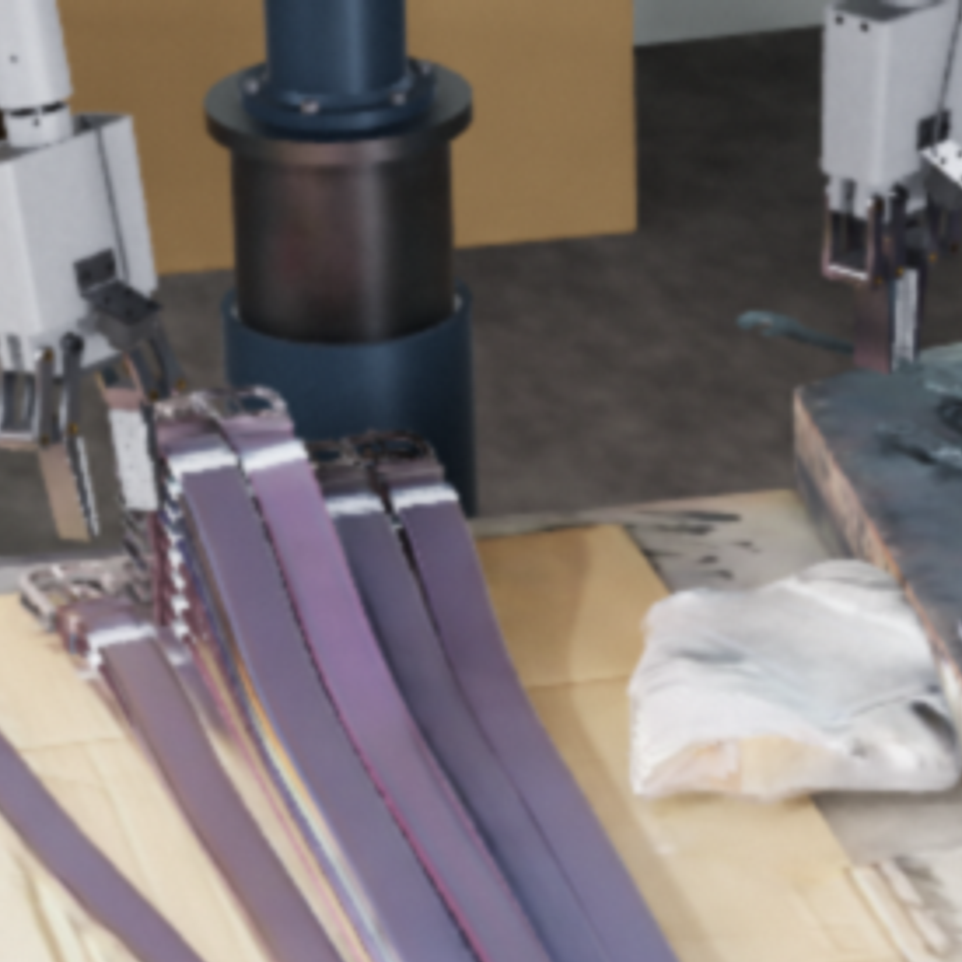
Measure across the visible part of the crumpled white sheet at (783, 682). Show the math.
Real size ≈ 16.4 cm
Opposite edges: (630, 696), (937, 670)
Size in the image = √((937 − 630)² + (696 − 670)²) = 308 px
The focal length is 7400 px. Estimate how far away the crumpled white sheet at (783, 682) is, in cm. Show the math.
Distance = focal length × real size / size in the image = 7400 × 16.4 / 308 = 394.0 cm
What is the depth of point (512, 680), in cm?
396.6
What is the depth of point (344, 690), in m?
3.922
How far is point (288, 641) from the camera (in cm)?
395.9
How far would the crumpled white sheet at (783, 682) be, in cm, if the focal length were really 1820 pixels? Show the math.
Distance = focal length × real size / size in the image = 1820 × 16.4 / 308 = 96.9 cm
